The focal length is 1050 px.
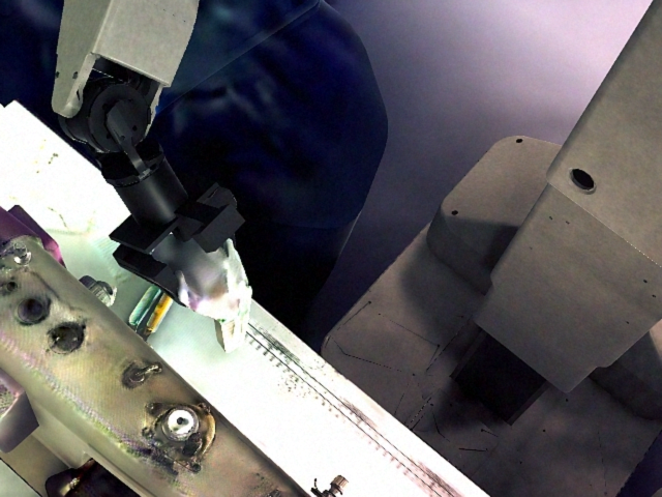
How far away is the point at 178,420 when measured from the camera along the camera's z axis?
2.849 ft

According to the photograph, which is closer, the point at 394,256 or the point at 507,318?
the point at 507,318

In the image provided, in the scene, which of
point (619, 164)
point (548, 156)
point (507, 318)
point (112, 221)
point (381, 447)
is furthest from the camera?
point (548, 156)

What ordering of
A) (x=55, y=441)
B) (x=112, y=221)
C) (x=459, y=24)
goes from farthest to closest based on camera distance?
1. (x=459, y=24)
2. (x=112, y=221)
3. (x=55, y=441)

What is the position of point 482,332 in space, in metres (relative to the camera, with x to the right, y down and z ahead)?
(0.216, 0.120, 1.494)

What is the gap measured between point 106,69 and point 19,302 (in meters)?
0.24

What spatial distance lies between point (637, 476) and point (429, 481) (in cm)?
89.9

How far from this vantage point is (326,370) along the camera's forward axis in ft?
3.79

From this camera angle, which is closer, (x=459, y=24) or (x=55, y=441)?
(x=55, y=441)

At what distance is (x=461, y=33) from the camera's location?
225.9 cm

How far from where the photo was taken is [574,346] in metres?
1.30

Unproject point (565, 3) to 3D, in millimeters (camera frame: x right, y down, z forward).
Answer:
(520, -543, 2330)

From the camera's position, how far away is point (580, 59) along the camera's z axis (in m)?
2.27

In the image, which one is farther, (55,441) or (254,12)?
(254,12)

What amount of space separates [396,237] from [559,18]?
67.5 cm

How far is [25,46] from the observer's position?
4.750ft

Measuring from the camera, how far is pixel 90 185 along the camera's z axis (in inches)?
47.88

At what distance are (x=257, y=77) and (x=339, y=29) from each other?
0.19 m

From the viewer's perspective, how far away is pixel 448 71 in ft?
7.25

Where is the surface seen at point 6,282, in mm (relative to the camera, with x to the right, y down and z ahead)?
(-285, 30, 921)

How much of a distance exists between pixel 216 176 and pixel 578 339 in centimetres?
55.5

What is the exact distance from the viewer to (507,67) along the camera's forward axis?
223.5 cm

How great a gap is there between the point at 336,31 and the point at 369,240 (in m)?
0.52
